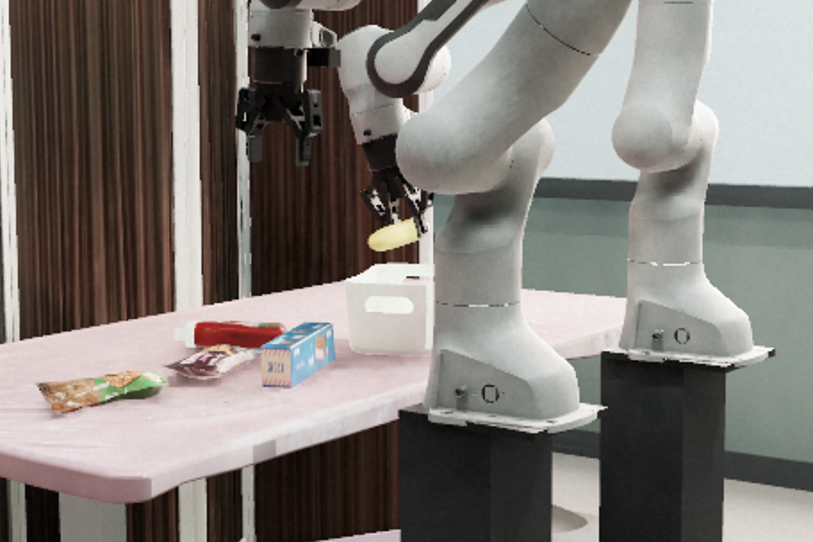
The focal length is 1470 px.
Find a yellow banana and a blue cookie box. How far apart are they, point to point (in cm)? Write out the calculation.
Yellow banana: at (407, 230), depth ≈ 235.8 cm
Blue cookie box: at (307, 344), depth ≈ 209.1 cm
Gap across the image ≈ 22.2 cm
Depth gap = 235.8 − 209.1 = 26.7 cm
Distance = √(gap across the image² + depth gap²) = √(22.2² + 26.7²) = 34.7 cm
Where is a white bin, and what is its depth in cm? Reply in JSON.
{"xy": [391, 309], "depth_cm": 246.4}
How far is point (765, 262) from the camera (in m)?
4.073
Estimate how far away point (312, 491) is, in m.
3.270
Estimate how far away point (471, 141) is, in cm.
174.2
